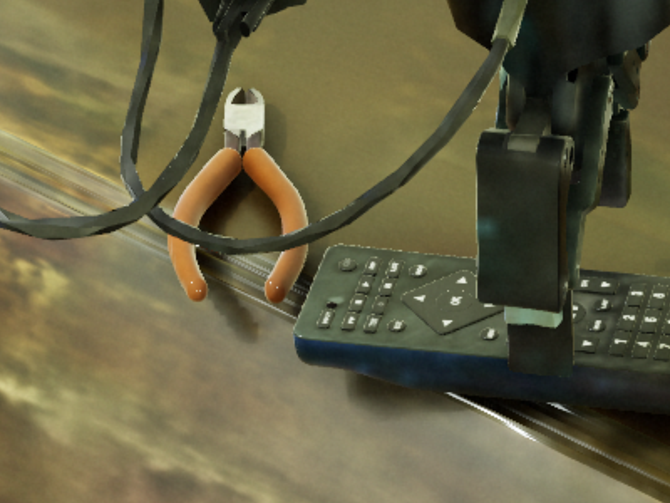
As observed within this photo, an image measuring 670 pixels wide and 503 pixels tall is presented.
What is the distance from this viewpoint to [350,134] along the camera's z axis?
1594 millimetres

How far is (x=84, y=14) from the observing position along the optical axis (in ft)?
5.461

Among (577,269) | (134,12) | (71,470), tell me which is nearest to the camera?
(577,269)

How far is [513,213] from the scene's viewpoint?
4.462ft

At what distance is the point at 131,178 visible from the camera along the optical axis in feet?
4.276

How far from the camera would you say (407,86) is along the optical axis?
5.306ft

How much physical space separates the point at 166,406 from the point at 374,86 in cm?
16.1

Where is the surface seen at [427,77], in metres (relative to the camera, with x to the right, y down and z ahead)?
(0.034, -0.064, 1.621)

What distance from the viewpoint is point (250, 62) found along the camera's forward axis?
163.4 centimetres

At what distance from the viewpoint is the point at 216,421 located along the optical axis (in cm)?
152.1

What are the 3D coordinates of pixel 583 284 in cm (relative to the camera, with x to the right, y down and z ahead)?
(8.3, 1.1, 147.6)

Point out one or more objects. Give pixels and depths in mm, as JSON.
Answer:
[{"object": "remote control", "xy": [416, 322], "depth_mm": 1466}, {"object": "pliers", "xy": [211, 180], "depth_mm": 1555}]

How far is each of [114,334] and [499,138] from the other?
0.242 metres

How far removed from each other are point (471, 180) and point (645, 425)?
151mm

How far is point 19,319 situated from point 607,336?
0.769 ft

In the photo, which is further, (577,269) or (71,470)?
(71,470)

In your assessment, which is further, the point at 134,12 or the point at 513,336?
the point at 134,12

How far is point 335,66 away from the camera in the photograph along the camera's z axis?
5.346ft
